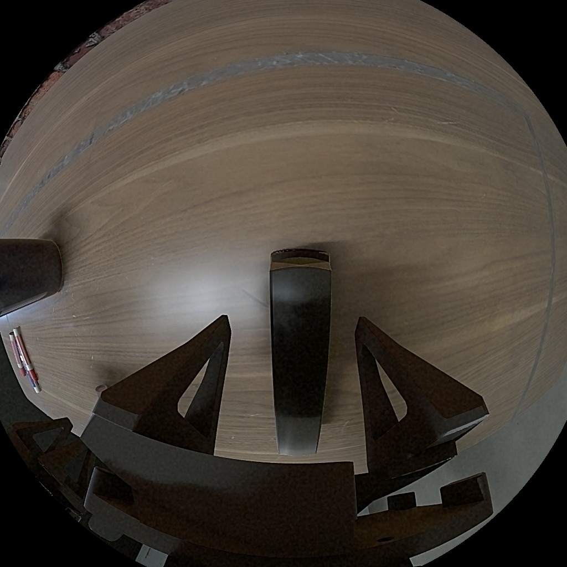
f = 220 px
**From where this photo was taken, how far away is the surface at [398, 259]?
(a) 138 millimeters
(b) 77 millimeters
(c) 249 millimeters
(d) 449 millimeters**
(a) 138 millimeters

**At what distance from the camera does the surface at [118, 196] appear?
(a) 141 millimeters
(b) 298 millimeters**
(a) 141 millimeters

**Which is the closer of the two, the black stapler near [300, 312] or the surface at [335, 209]?
(a) the surface at [335, 209]
(b) the black stapler near [300, 312]**
(b) the black stapler near [300, 312]

**I want to know how far the surface at [198, 52] is from the camera.
(a) 111 millimeters
(b) 61 millimeters**
(a) 111 millimeters

**What depth does the camera see the surface at [448, 366] at?
(a) 151 millimeters
(b) 278 millimeters**
(a) 151 millimeters

**please estimate depth for the surface at [276, 139]
(a) 128 millimeters
(b) 228 millimeters**
(a) 128 millimeters

